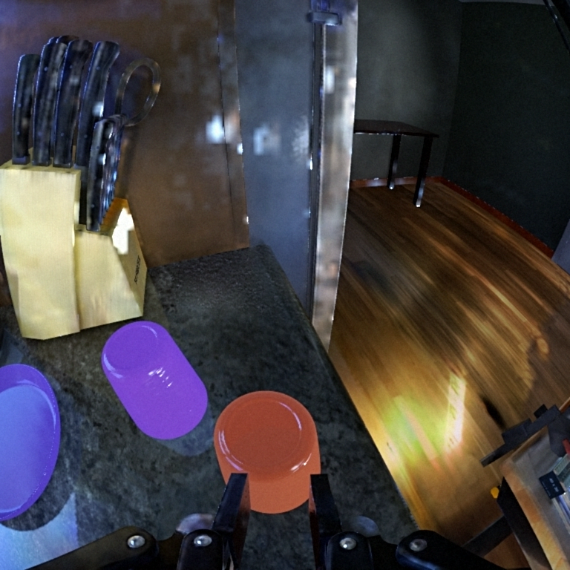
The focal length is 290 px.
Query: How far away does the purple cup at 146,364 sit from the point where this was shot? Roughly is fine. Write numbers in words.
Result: seven inches
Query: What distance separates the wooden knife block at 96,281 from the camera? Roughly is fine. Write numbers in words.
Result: eleven inches
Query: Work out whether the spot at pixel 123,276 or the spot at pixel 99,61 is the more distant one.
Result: the spot at pixel 123,276
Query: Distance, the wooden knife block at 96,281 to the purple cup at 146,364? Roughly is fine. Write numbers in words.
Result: six inches
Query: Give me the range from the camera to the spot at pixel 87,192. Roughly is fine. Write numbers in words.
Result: nine inches
